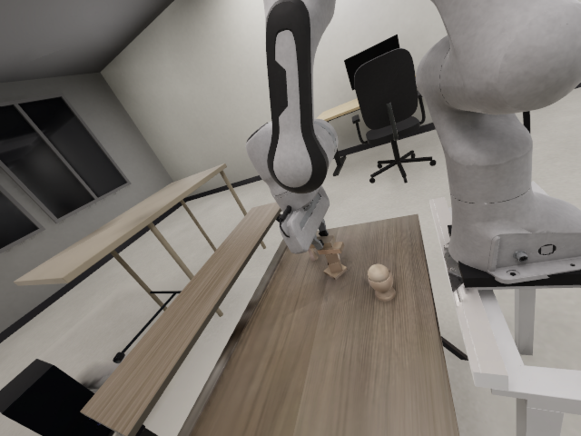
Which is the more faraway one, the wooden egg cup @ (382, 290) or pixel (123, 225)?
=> Pixel (123, 225).
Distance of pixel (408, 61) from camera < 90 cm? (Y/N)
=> N.
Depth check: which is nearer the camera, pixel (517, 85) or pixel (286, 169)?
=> Pixel (517, 85).
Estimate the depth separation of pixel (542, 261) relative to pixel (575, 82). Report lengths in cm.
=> 16.2 cm.
